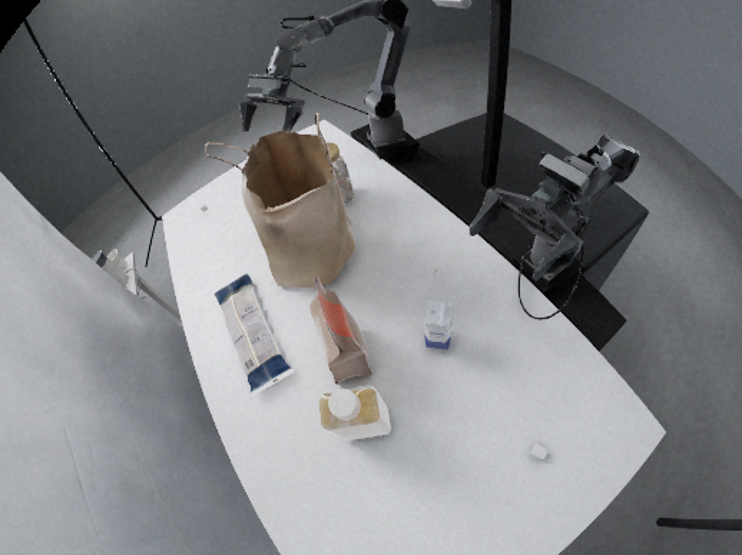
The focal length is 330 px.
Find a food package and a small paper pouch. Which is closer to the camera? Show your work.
Food package: at (244, 322), depth ~ 64.5 cm
Small paper pouch: at (334, 326), depth ~ 49.0 cm
Comparison: 49.0 < 64.5
Closer: small paper pouch
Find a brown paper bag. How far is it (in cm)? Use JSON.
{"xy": [297, 178], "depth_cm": 69.9}
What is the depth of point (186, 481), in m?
0.75
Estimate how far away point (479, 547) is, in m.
0.43
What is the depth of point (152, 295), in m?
1.23
